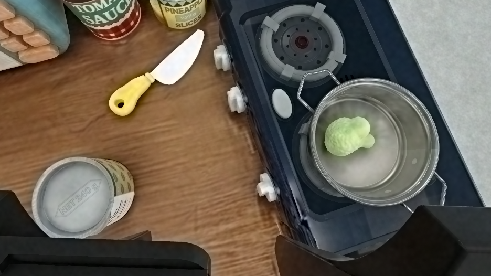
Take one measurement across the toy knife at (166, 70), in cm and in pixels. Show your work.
Physical span: about 12.1 cm
Opposite edges: (112, 111), (201, 44)
Apparent span = sqrt((201 - 112)^2 + (111 - 44)^2) = 111 px
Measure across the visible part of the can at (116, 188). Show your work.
Physical span: about 5.9 cm
Opposite edges: (109, 159), (123, 217)
Apparent span = sqrt((123 - 109)^2 + (217 - 159)^2) = 60 px
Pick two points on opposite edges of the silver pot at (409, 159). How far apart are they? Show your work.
Physical span: about 9.9 cm
Opposite edges: (359, 78), (386, 206)
Apparent span = sqrt((386 - 359)^2 + (206 - 78)^2) = 131 px
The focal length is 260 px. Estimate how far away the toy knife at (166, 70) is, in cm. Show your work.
Depth = focal length * physical span / apparent span = 260 * 12.1 / 111 = 28.3 cm
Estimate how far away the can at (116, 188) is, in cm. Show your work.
Depth = focal length * physical span / apparent span = 260 * 5.9 / 60 = 25.6 cm
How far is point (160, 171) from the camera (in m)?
0.275
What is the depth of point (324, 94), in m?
0.252
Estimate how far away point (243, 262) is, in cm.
26.0
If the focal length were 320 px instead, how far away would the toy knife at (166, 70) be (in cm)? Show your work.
Depth = focal length * physical span / apparent span = 320 * 12.1 / 111 = 34.9 cm
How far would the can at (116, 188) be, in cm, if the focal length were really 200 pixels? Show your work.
Depth = focal length * physical span / apparent span = 200 * 5.9 / 60 = 19.7 cm
